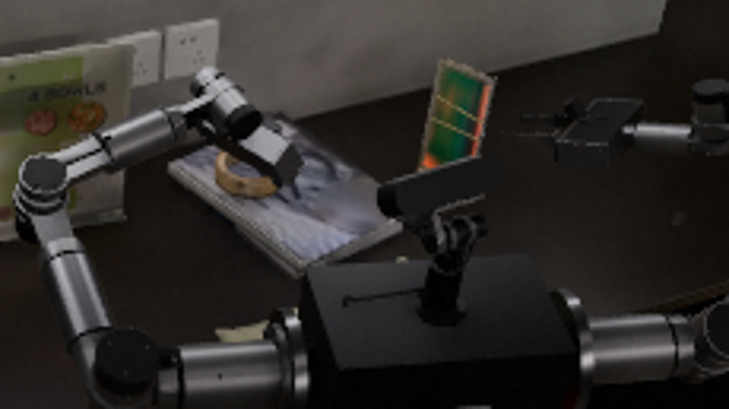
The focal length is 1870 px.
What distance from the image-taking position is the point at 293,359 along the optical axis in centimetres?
215.2

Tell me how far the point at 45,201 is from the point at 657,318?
77.3 cm

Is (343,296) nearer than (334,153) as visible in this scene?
Yes

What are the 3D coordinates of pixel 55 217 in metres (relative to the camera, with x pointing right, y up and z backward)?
(-0.390, -0.016, -2.352)

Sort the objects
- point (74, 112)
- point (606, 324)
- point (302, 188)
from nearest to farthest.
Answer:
point (606, 324) → point (74, 112) → point (302, 188)

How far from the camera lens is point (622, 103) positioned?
281.5 centimetres

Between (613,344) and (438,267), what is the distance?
0.26 m

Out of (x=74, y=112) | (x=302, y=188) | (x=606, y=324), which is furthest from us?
(x=302, y=188)

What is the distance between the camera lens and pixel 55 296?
2272mm

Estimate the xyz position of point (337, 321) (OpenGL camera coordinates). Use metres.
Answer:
(-0.031, -0.136, -2.172)

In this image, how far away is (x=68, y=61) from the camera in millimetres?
2599

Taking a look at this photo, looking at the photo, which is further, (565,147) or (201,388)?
(565,147)

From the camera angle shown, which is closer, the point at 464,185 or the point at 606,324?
the point at 464,185

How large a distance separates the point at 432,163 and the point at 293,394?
0.86 meters

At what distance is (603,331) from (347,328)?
1.111ft

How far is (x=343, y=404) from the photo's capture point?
7.040ft

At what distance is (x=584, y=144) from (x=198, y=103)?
1.963ft

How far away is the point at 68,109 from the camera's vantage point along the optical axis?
2651 millimetres

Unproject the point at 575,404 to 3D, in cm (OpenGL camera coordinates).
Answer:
(25.3, -23.9, -226.7)

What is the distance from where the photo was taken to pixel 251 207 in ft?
9.19

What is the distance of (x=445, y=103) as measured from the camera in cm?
288.4

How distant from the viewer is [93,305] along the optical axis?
225.6 centimetres

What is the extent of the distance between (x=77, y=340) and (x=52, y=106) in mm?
505
